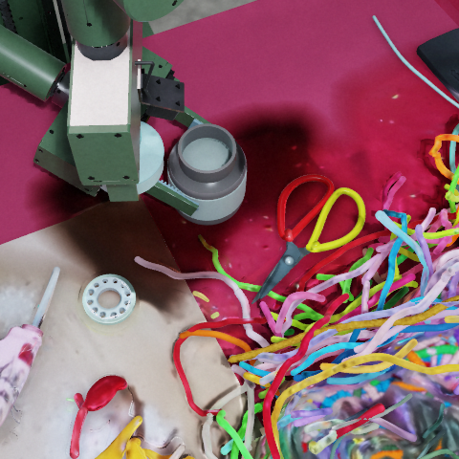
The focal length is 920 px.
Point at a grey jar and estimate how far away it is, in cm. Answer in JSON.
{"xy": [206, 152], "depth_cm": 92.7}
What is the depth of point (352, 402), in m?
0.779
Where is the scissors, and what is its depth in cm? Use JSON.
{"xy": [291, 249], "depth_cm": 93.6}
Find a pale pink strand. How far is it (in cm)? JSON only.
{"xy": [236, 289], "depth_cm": 91.5}
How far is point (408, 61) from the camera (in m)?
1.050
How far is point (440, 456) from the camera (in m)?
0.761
